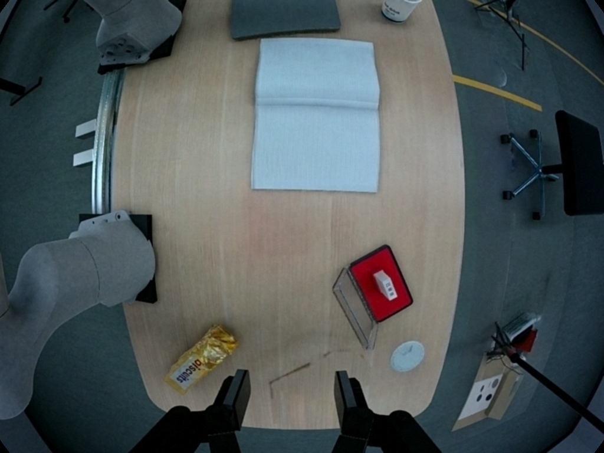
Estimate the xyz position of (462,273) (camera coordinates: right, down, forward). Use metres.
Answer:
(0.846, 0.247, 1.143)

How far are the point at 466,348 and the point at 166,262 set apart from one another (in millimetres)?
1596

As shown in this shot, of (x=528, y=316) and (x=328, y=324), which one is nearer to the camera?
(x=328, y=324)

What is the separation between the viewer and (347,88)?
0.378 m

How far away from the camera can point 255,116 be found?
0.405 metres

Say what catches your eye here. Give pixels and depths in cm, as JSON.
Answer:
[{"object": "golden snack packet", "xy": [181, 373], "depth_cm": 40.0}, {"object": "office chair", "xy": [583, 166], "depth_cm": 60.7}, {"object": "open white notebook", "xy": [332, 77], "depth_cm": 37.9}, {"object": "rectangular stamp", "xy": [379, 278], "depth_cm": 37.6}]

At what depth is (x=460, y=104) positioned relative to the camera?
106.9 cm

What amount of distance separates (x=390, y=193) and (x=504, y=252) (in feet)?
4.117

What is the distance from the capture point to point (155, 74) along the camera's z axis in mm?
399

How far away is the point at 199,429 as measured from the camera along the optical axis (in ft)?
0.294

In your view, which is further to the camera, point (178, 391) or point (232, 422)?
point (178, 391)

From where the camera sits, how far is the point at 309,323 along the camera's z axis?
43.8 cm

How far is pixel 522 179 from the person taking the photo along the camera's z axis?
109.8 centimetres

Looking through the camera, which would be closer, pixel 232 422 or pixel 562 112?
pixel 232 422

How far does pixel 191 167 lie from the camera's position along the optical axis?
16.35 inches

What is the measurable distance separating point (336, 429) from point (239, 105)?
1.721 metres

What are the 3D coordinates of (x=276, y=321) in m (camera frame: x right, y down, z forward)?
(-0.045, 0.172, 0.438)

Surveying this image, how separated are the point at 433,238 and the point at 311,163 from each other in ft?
0.848
